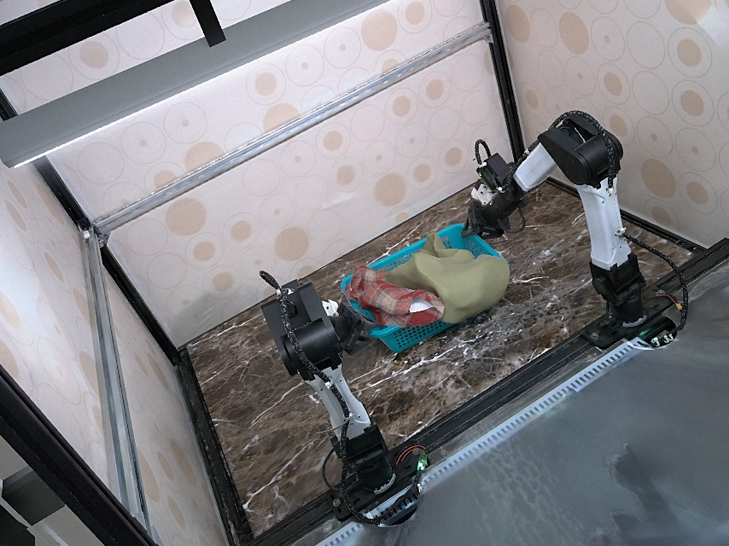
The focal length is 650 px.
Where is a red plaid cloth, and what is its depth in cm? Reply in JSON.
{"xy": [401, 313], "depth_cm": 136.9}
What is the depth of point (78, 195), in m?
1.56
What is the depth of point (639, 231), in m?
1.56
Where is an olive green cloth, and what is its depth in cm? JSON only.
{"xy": [461, 275], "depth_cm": 139.2}
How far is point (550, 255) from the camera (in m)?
1.59
